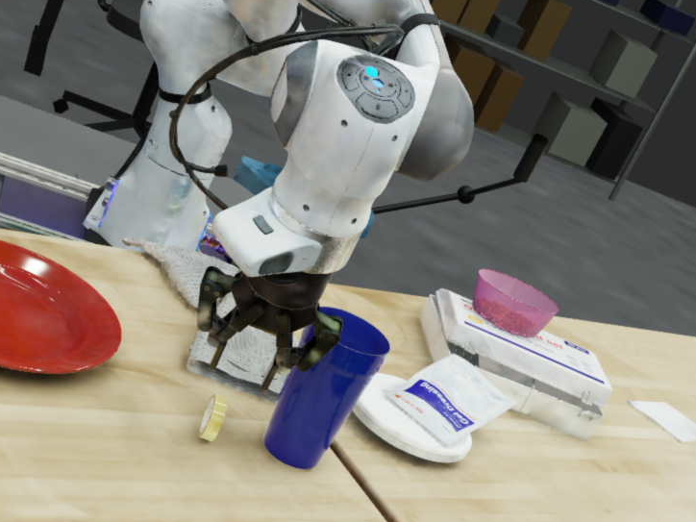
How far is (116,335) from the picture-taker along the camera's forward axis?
4.286 feet

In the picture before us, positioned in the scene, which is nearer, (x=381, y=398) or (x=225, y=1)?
(x=381, y=398)

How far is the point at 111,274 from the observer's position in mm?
1492

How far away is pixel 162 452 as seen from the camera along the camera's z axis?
3.932 ft

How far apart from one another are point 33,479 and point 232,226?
276 millimetres

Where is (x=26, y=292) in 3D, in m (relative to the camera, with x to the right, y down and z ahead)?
(-0.347, 0.034, 1.353)

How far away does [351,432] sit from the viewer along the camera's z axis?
1.403 m

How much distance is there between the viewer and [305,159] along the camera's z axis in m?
1.028

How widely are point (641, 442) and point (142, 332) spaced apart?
2.444ft

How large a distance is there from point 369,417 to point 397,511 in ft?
0.445

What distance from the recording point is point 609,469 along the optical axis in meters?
1.622

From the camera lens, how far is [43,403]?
3.881 feet

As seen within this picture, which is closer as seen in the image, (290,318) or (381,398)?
(290,318)

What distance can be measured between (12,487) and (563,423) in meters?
0.829

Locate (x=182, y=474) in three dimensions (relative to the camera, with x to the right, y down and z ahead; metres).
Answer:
(-0.155, 0.200, 1.180)

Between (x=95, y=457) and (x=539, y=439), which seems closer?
(x=95, y=457)

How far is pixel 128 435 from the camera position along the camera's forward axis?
3.933 feet
